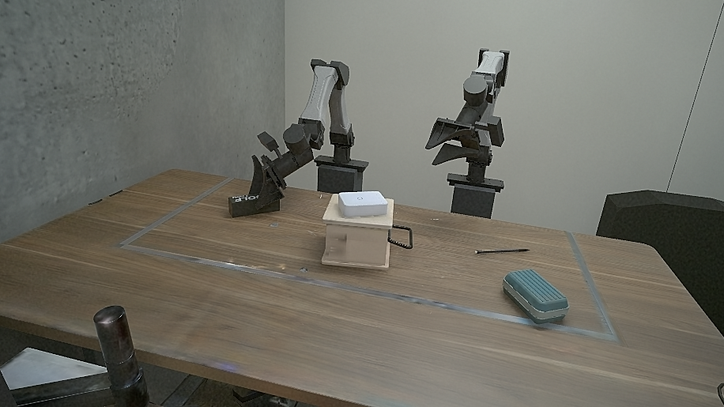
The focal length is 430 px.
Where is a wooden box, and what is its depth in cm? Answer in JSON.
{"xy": [364, 250], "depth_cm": 93.4}
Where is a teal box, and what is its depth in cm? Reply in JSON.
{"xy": [530, 287], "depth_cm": 83.6}
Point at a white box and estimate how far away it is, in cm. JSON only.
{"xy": [349, 201], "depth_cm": 93.4}
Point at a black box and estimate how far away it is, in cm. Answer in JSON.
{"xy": [236, 209], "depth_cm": 112.1}
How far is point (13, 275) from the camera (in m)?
0.82
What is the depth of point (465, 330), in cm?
77.4
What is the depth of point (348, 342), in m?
0.72
